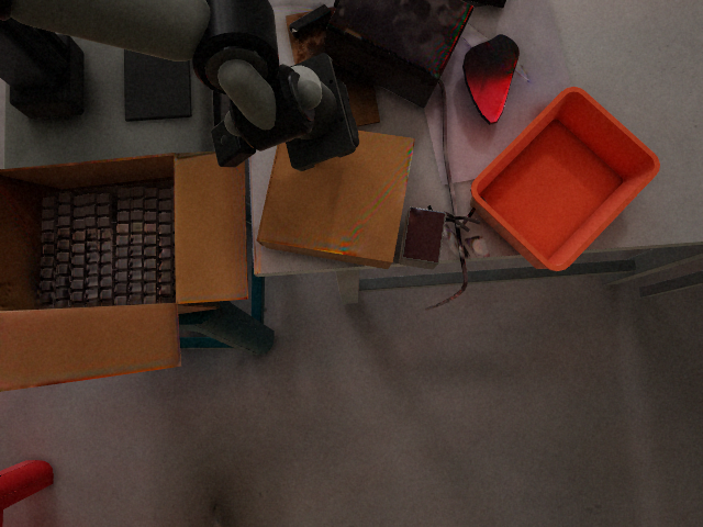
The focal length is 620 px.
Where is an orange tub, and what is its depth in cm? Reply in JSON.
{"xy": [551, 215], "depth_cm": 76.5}
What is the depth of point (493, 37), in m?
0.77
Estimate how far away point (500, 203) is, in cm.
76.8
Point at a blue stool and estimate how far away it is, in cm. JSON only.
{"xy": [236, 331], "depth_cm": 122.9}
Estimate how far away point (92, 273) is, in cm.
99.5
